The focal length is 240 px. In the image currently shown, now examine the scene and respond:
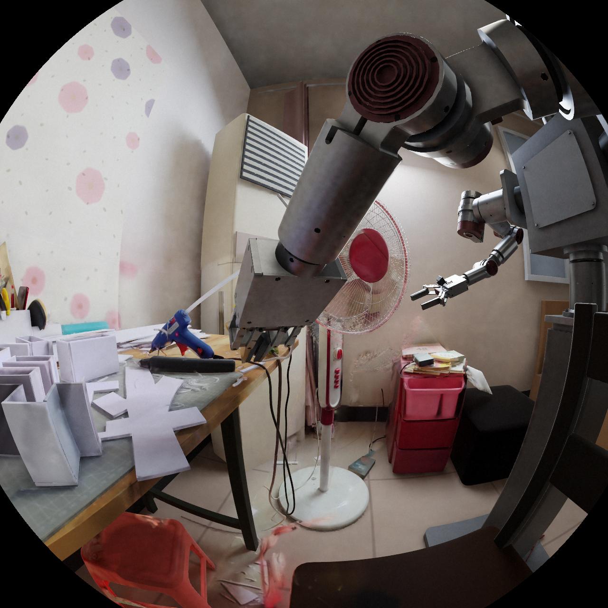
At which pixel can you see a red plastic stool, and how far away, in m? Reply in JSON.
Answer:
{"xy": [170, 545], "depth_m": 0.296}

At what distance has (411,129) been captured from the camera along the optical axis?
93 mm

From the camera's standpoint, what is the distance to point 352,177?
115mm

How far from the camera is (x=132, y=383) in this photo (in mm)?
254

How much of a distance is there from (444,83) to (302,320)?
0.228 m

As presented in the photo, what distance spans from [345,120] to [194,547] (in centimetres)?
85.4

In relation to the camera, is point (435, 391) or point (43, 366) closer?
point (43, 366)

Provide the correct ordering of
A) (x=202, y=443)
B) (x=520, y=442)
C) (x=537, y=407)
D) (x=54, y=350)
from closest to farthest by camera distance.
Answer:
(x=54, y=350) < (x=537, y=407) < (x=520, y=442) < (x=202, y=443)

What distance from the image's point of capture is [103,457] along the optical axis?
4.41 inches

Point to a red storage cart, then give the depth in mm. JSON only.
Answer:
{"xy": [408, 442], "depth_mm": 899}

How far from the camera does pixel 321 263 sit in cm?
16.9

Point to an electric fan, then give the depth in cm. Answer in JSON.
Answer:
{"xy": [334, 486], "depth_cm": 82.5}

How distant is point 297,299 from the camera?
0.212 meters

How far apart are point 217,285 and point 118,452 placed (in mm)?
304

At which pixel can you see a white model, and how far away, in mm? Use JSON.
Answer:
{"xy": [50, 412], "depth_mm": 75}

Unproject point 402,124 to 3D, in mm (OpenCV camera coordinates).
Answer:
(47, -87, 89)

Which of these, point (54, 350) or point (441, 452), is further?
point (441, 452)

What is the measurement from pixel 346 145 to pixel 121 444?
25.9 centimetres

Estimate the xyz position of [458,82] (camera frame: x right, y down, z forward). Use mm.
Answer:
(82, -118, 72)

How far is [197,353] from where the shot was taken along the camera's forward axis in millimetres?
398

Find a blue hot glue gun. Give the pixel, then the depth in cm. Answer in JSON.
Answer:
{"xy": [178, 323], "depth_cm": 39.4}

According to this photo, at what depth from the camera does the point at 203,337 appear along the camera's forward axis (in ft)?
2.066
